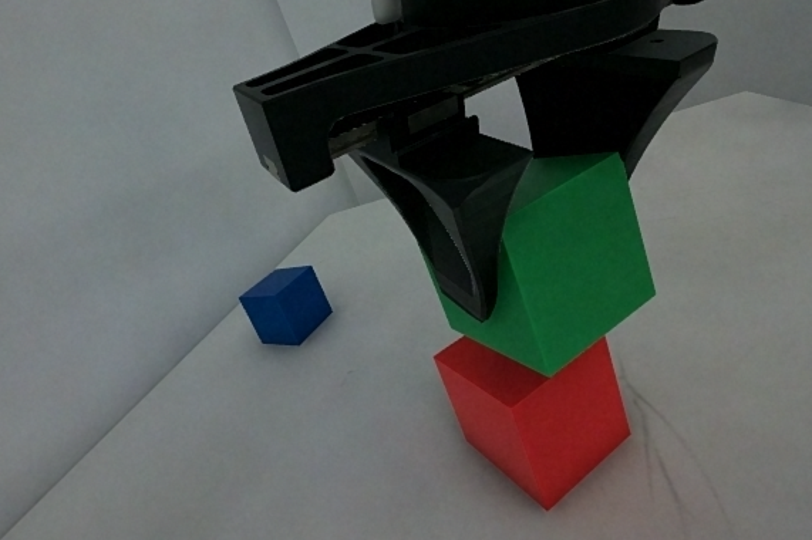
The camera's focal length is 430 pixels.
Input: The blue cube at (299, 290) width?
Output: 2.8 in
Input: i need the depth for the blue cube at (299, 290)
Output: 14.7 in
